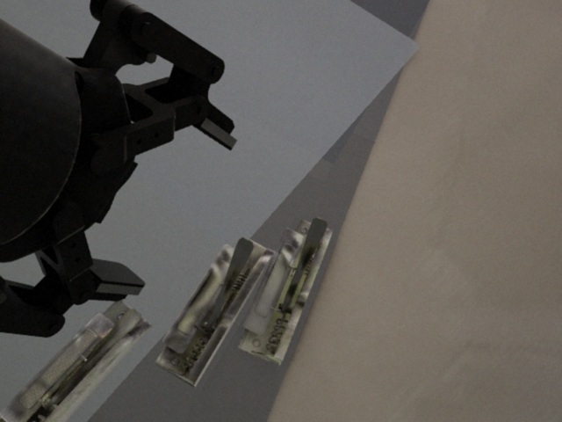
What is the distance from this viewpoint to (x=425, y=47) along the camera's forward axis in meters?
0.462

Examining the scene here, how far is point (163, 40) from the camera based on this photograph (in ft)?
0.658

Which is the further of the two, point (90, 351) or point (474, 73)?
point (474, 73)

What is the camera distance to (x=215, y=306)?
31.2 cm

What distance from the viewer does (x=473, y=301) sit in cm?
36.2

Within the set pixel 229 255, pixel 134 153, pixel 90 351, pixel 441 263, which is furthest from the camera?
pixel 441 263

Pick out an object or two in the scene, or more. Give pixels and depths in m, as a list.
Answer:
- grey open folder (181, 366): 0.316 m

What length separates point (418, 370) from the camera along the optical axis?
0.336 metres

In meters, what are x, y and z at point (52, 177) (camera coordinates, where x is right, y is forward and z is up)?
(-0.070, 0.160, 0.010)

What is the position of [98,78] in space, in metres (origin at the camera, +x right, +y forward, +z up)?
(-0.066, 0.190, 0.048)

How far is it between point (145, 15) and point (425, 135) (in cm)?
28.4

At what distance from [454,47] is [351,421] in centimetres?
32.9

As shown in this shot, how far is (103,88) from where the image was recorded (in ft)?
0.628

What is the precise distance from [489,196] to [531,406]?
151 millimetres

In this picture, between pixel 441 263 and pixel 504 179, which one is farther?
pixel 504 179

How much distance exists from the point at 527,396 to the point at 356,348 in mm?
114

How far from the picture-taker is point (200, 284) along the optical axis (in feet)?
1.090

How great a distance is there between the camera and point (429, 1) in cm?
48.9
